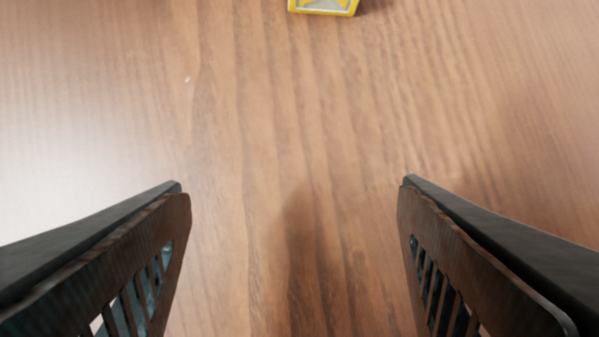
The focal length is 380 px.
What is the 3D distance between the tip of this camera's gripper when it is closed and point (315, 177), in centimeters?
5.5

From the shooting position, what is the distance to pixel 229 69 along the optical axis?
0.528 feet

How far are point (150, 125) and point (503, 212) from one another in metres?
0.148

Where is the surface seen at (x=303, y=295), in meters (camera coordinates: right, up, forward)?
(0.001, -0.048, 0.143)

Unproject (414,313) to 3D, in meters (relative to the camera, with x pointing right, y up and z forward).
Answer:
(0.026, -0.033, 0.086)

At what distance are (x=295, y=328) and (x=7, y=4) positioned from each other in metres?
0.176

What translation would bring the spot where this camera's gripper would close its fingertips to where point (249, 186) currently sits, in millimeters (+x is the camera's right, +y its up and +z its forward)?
(-18, 1, 51)

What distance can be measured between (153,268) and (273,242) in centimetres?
6.4

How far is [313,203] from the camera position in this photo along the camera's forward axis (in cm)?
15.1

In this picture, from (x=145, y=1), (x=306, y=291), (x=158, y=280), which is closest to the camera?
(x=158, y=280)

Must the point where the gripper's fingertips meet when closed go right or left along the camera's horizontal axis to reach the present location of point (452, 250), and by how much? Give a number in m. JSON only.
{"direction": "right", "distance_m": 0.026}

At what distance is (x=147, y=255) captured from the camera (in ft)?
0.242

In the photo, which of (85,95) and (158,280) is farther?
(85,95)

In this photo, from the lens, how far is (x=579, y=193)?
0.161 m

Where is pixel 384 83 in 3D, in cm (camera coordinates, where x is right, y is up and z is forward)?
(3.7, 3.7, 16.5)

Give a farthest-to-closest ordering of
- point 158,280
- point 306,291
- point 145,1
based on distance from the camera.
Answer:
point 145,1 → point 306,291 → point 158,280

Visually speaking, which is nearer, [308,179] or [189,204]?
[189,204]

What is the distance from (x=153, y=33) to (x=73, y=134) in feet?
0.173

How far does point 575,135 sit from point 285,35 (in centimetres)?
13.4

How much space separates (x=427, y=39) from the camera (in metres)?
0.172

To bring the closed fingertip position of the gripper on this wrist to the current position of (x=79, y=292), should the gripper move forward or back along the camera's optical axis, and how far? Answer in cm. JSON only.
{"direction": "back", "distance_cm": 4.8}

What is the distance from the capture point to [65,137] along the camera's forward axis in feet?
0.490

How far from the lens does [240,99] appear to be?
158 mm

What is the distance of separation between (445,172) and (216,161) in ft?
0.309

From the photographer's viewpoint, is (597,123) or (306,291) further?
(597,123)

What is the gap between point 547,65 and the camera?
0.570 feet

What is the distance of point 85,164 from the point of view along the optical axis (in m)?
0.148
